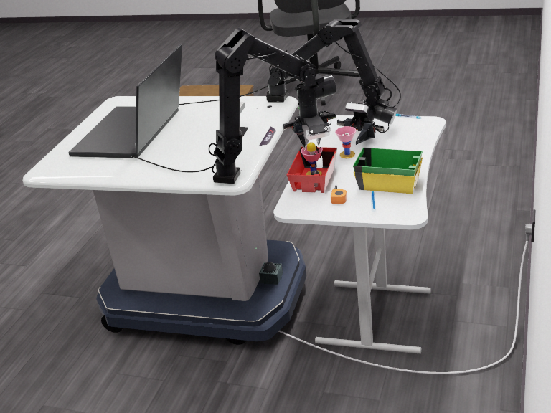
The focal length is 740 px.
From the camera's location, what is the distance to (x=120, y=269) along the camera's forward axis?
2842 millimetres

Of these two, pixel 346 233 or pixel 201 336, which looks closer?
pixel 201 336

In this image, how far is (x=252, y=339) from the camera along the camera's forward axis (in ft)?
8.78

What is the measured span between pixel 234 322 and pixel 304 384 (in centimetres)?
33.8

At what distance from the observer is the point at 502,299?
281.0cm

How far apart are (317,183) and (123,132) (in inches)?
29.48

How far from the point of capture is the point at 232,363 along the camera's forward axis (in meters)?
2.68

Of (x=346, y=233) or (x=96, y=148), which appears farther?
(x=346, y=233)

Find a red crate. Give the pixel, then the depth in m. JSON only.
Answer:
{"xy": [303, 166], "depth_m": 2.460}

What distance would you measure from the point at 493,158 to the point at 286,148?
3.602 feet

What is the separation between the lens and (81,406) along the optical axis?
2.58 meters

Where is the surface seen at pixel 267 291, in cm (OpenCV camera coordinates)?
(-3.1, 31.8, 278.7)

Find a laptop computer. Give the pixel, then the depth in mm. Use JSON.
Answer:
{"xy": [122, 134], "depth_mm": 2615}

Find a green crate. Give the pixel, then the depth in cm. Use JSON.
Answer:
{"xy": [371, 157], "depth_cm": 236.2}

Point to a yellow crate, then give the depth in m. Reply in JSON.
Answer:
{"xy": [408, 181], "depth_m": 2.232}

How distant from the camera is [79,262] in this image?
3.35 m

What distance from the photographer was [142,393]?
259.9 centimetres

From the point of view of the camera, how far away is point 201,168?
7.767 feet

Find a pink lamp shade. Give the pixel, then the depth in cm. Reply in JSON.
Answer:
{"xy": [351, 135], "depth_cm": 245.1}

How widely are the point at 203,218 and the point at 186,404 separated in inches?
25.09

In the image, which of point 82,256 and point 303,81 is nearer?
point 303,81

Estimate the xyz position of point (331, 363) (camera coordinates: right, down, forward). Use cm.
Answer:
(19.6, 55.4, 262.0)
